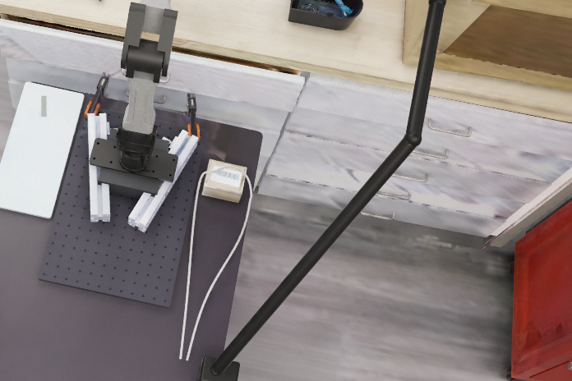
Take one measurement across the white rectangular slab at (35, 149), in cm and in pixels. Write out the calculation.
Real size ≈ 15.1 cm
Edges: (6, 141), (67, 158)
Apparent size = √((67 - 6)² + (158 - 141)²) = 63 px
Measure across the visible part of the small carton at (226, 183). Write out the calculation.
Real size ≈ 9.2 cm
Edges: (204, 178), (243, 187)
Apparent size = √((243 - 204)² + (187 - 178)²) = 40 px
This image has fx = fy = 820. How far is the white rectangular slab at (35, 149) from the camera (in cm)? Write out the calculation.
Depth = focal length · real size / apparent size = 820 · 15.1 / 63 = 196.5 cm
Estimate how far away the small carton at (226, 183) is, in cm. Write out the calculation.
Depth = focal length · real size / apparent size = 820 · 9.2 / 40 = 188.6 cm
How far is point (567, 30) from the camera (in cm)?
181.4
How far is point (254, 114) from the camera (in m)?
2.213
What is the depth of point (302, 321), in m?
2.631
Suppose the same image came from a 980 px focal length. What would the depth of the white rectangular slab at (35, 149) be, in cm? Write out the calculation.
Depth = focal length · real size / apparent size = 980 · 15.1 / 63 = 234.9 cm
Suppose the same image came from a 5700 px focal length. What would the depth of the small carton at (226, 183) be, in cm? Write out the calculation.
Depth = focal length · real size / apparent size = 5700 · 9.2 / 40 = 1311.0 cm
